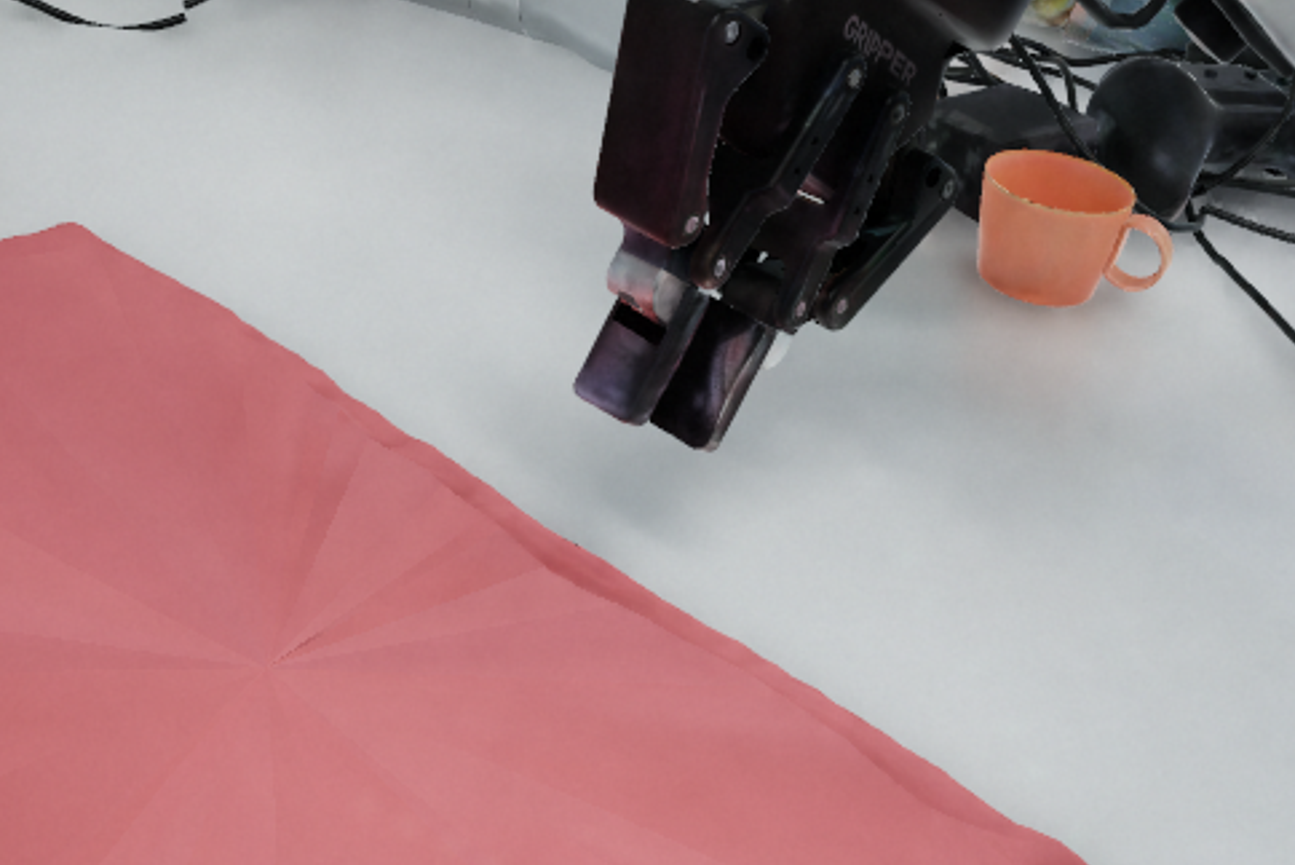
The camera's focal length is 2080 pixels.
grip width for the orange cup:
70 millimeters.
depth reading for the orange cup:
763 millimeters.
